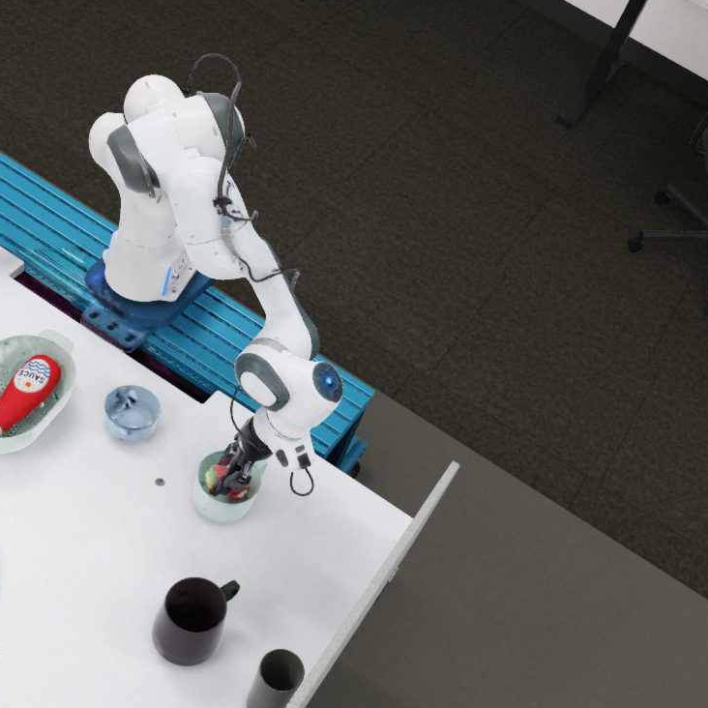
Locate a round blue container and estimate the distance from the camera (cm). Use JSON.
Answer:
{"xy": [128, 424], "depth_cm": 208.3}

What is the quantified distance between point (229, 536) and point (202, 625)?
0.647ft

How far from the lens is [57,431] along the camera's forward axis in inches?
80.05

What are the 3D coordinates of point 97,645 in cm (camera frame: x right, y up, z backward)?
(-44.5, -50.5, -177.5)

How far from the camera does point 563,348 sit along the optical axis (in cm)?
343.6

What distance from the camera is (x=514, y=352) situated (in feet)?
11.032

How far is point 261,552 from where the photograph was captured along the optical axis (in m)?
1.978

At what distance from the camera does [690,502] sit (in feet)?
10.319

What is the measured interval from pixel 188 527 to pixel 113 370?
0.399 meters

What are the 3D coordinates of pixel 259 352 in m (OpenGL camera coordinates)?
(-0.155, 0.002, -1.712)

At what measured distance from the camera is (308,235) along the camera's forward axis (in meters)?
3.460

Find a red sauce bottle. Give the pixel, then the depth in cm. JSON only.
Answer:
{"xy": [20, 400], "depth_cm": 197.6}

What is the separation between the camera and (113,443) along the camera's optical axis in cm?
205.0

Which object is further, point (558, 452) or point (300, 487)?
point (558, 452)

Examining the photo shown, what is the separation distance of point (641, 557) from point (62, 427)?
68.22 inches

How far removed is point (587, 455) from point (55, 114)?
2.067 meters

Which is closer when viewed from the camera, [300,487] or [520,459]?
[300,487]

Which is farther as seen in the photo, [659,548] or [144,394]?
[659,548]

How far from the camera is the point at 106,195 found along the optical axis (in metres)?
3.330
